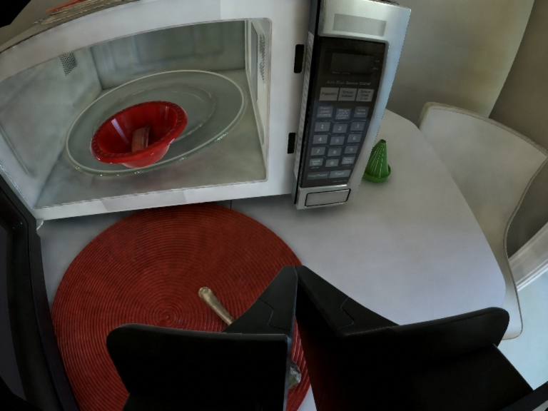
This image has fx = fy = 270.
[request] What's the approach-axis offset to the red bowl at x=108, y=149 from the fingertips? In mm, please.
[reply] 251 mm
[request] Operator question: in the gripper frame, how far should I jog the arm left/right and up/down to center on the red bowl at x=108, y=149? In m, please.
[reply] left by 0.245 m, up by 0.047 m
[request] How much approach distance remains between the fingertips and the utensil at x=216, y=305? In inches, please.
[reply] 6.6 in
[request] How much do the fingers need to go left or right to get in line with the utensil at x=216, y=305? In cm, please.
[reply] left by 7.5 cm
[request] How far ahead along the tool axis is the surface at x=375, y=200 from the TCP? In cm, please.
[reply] 32.0 cm
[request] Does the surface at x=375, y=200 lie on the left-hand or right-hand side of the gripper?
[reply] right
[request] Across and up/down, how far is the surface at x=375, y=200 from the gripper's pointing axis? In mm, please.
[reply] right by 167 mm, down by 49 mm
